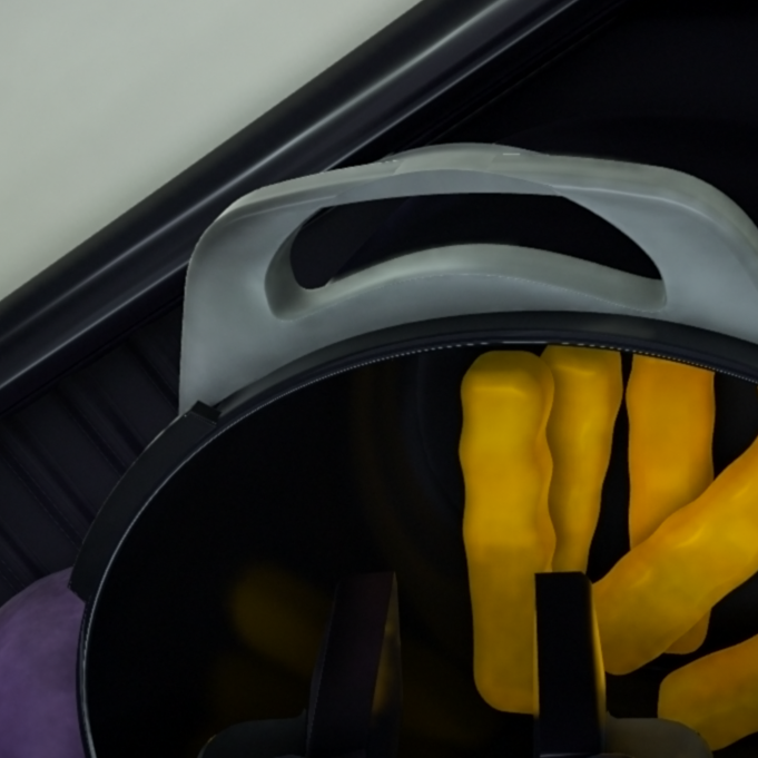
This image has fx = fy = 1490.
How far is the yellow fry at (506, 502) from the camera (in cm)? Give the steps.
Real span ≈ 5.4 cm
Edges: (505, 350), (508, 711)
Span in the image = √((508 - 505)² + (711 - 350)²) = 361 px
Distance = focal length × real span / span in the image = 1490 × 5.4 / 361 = 22.3 cm
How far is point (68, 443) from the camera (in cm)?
25.8
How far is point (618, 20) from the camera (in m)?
0.21
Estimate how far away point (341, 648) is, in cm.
16.9
